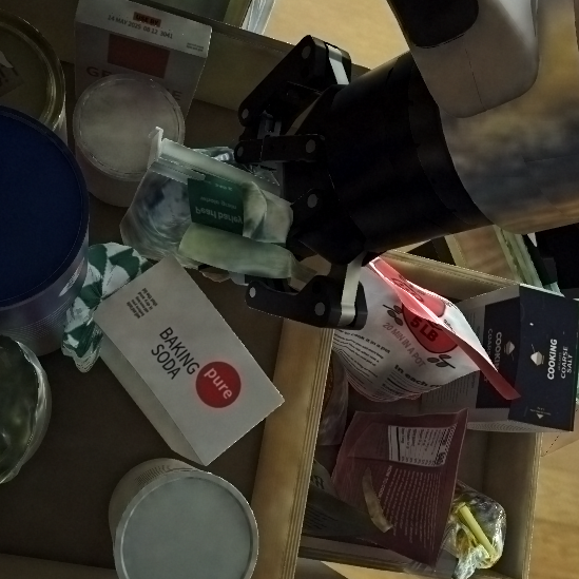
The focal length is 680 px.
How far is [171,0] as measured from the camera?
1.414ft

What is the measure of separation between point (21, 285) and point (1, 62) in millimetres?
137

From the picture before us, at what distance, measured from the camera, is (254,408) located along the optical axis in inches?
12.93

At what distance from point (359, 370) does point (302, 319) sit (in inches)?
16.87

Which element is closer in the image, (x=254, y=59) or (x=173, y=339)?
(x=173, y=339)

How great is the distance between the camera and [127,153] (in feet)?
1.28

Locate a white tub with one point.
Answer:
(176, 548)

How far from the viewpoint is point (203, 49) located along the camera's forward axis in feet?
1.23

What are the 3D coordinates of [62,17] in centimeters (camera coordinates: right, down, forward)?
(-13.3, -15.9, 39.8)

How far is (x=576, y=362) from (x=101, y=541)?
19.67 inches

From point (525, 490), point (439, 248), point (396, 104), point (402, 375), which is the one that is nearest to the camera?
point (396, 104)

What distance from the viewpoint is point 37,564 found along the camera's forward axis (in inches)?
14.75

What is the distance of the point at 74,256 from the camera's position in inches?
9.26

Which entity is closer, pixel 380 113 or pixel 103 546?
pixel 380 113

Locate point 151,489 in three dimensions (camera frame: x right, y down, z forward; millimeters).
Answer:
(-63, 92, 308)

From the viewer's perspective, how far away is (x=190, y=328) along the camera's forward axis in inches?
12.80

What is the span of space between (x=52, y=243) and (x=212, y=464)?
0.23 meters

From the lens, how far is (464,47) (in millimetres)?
212
